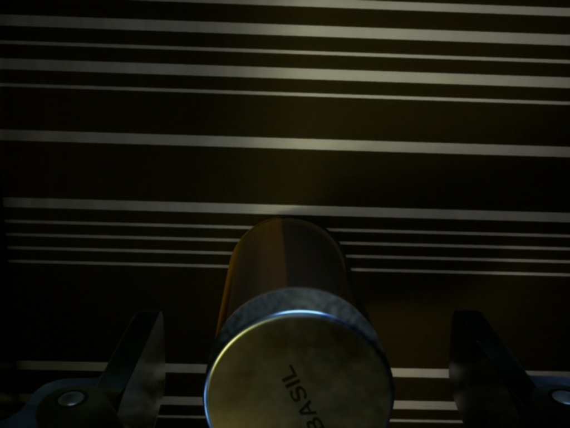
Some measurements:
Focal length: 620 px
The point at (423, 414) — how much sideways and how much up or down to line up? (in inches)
You'd go 2.0in to the right and 2.8in down.

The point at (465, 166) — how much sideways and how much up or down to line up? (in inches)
You'd go 2.3in to the right and 1.1in up.

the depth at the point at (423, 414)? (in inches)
It's about 9.8in away.

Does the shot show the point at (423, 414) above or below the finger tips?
The point at (423, 414) appears below the finger tips in the shot.

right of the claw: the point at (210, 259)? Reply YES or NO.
NO

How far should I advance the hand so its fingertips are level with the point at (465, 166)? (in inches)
2.9in.

